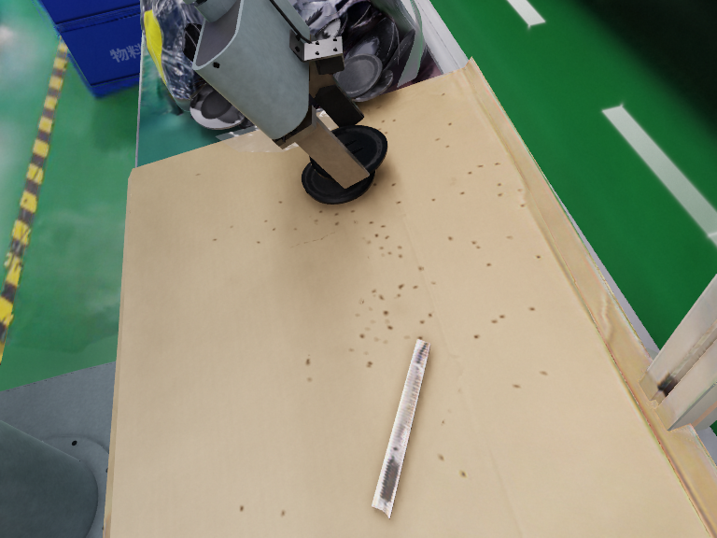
[request] Tell me if the thin white strip near (386, 481) is nearer to the camera than 6 inches. Return a boolean.
[reply] false
[request] what is distance of pixel (223, 467) to the camera
Answer in inches. Leave out the unit.
[reply] 16.4
[request] How far does the camera sit from pixel (220, 101) in inches? Leave out the unit.
[reply] 26.6
